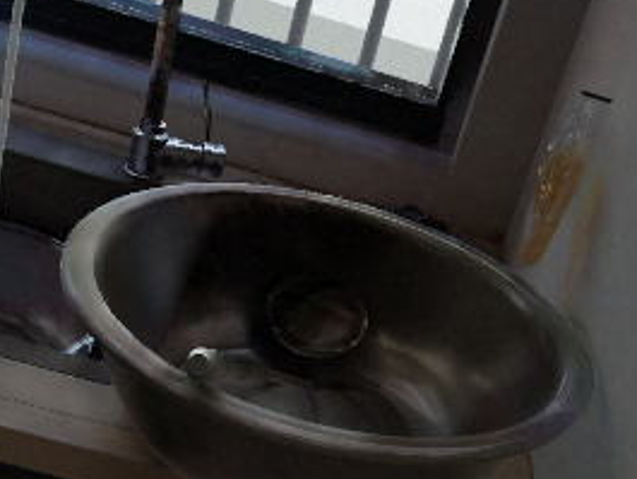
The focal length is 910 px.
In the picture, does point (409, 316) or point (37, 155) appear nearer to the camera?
point (409, 316)

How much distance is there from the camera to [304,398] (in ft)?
2.462

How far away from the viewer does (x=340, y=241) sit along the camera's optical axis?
83.4 centimetres

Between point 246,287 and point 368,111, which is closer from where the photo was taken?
point 246,287

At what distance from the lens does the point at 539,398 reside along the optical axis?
66.9 centimetres

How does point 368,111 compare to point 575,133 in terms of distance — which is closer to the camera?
point 575,133

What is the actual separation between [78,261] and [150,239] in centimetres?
13.1

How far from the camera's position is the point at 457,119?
119.7 cm

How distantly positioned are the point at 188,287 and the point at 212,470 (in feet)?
0.808

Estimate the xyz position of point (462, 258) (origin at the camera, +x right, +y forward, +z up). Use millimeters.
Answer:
(128, 798, -17)

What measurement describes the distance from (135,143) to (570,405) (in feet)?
2.102

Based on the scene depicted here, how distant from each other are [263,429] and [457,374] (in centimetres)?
31.9

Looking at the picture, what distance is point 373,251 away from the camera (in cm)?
83.2

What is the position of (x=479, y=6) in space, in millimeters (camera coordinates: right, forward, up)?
(205, 1137, 298)

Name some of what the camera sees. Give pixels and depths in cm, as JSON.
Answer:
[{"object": "metal tap", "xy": [186, 155], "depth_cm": 107.4}]

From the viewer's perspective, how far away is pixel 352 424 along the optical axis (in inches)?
28.79

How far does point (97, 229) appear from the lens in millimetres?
661

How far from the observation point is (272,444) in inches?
20.57
